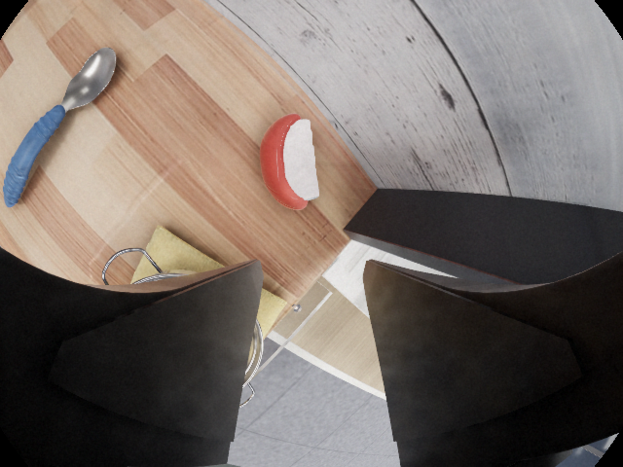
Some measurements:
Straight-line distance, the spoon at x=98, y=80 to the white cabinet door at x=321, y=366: 436 mm.
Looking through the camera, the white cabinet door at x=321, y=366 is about 362 mm away.
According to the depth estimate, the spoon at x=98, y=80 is 105 mm from the camera.
